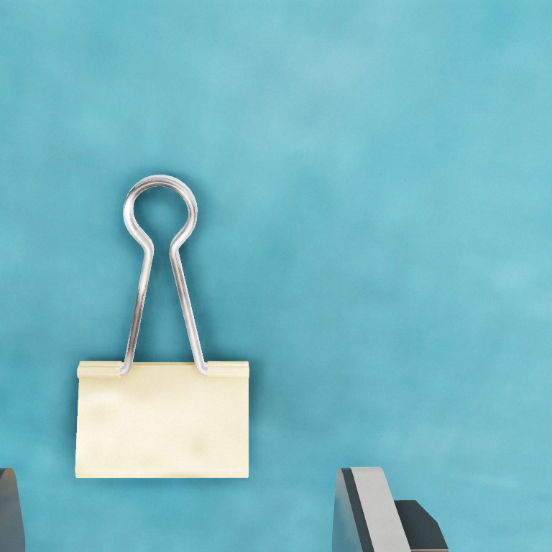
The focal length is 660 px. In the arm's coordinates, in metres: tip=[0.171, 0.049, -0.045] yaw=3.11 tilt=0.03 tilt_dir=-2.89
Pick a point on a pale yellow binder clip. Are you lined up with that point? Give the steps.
Pale yellow binder clip: at (166, 422)
Where the gripper would land: (181, 455)
Gap right in the picture: about -0.003 m
Gap up in the picture: about 0.006 m
Picture right, in the arm's axes = (cos(yaw), sin(yaw)) = (cos(3.11), sin(3.11)) = (-1.000, 0.032)
Picture up, in the arm's axes = (-sin(yaw), cos(yaw)) = (-0.032, -1.000)
Move = gap right * picture right + gap up * picture up = -0.003 * (-1.000, 0.032) + 0.006 * (-0.032, -1.000) = (0.003, -0.006) m
New position = tip + move = (0.171, 0.049) + (0.003, -0.006) = (0.174, 0.043) m
Length of the move = sqrt(0.003^2 + (-0.006)^2) = 0.007 m
Lined up (within 0.02 m)? 0.007 < 0.02, so yes
